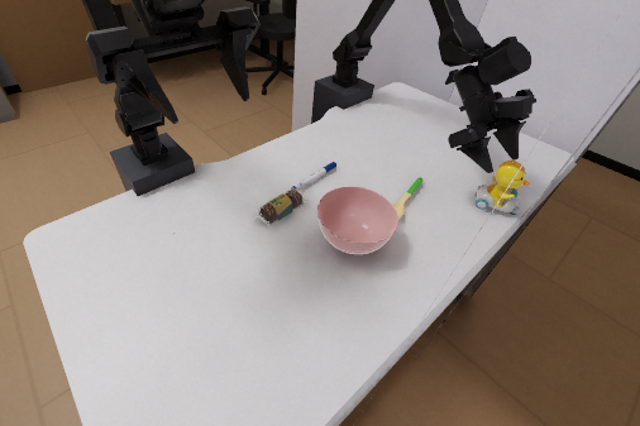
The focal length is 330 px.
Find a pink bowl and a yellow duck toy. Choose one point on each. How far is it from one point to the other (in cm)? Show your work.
Pink bowl: at (359, 219), depth ≈ 67.4 cm
Yellow duck toy: at (505, 171), depth ≈ 66.0 cm
Difference in the image plane ≈ 30.7 cm
Depth difference = 67.4 − 66.0 = 1.4 cm
Distance = √(difference in the image plane² + depth difference²) = √(30.7² + 1.4²) = 30.7 cm
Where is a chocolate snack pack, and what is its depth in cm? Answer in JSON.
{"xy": [280, 204], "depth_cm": 67.1}
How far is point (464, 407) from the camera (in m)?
1.096
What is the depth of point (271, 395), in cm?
44.6
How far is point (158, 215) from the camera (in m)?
0.681
